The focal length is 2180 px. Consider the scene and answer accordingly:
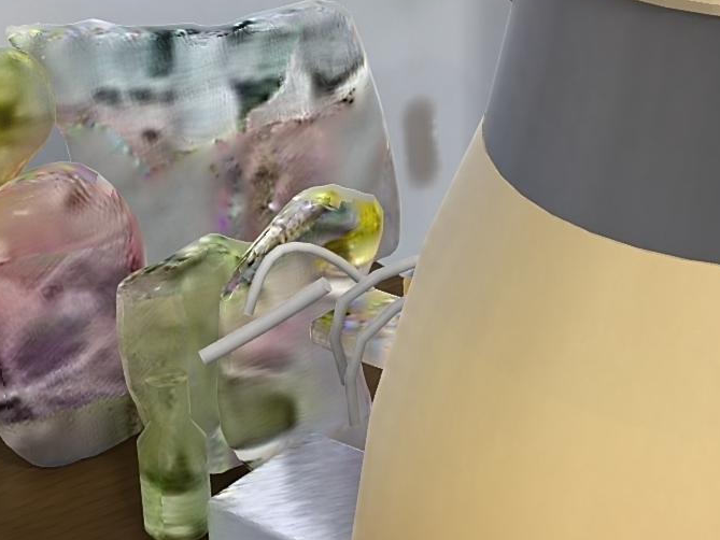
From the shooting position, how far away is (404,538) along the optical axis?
1.190ft

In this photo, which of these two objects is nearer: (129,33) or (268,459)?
(268,459)

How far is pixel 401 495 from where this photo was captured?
14.31 inches

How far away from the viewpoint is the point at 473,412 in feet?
1.132

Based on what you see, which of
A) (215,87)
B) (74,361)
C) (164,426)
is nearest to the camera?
(164,426)

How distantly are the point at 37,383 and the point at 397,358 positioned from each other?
0.398 meters

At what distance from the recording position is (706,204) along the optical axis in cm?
31.7

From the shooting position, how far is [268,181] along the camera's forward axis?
86.2 cm

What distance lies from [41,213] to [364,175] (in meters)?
0.192

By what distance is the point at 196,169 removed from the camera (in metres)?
0.839

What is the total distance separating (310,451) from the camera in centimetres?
72.2

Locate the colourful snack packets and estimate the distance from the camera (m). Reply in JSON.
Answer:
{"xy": [46, 361], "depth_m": 0.754}

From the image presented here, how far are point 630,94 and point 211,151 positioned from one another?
0.526 meters

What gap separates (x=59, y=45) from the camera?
78.5 cm

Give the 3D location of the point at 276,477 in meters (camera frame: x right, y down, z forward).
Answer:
(-0.027, 0.067, 0.708)

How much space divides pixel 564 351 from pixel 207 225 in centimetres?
53.0

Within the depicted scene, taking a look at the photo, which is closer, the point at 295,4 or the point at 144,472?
the point at 144,472

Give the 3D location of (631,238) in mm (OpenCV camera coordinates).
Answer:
(40, -5, 324)

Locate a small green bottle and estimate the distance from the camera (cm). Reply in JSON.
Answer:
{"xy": [169, 441], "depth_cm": 71.0}
